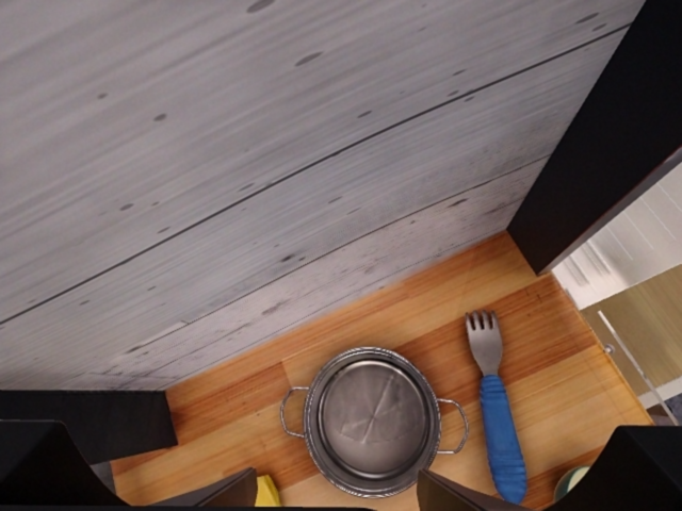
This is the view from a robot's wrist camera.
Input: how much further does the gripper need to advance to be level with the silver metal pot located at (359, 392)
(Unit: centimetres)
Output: Looks like 15.1 centimetres.
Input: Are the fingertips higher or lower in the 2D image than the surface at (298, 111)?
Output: The fingertips are lower in the 2D image.
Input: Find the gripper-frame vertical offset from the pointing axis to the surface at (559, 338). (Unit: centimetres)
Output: The up/down move of the end effector in its own frame that lines it up with the surface at (559, 338) is 4.6 centimetres down.
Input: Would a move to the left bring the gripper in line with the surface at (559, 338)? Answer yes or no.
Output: No.
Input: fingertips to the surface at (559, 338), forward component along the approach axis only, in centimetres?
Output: Around 15.9 centimetres to go.
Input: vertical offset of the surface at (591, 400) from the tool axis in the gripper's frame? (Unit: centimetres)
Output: The up/down move of the end effector in its own frame that lines it up with the surface at (591, 400) is 7.9 centimetres down.
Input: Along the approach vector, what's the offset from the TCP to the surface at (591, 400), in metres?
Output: 0.128 metres ahead.
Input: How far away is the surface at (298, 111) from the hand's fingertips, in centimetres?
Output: Approximately 12.9 centimetres.
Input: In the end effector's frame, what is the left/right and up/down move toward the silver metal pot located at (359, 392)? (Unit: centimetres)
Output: Shift 1.7 centimetres to the right and 9.1 centimetres down.
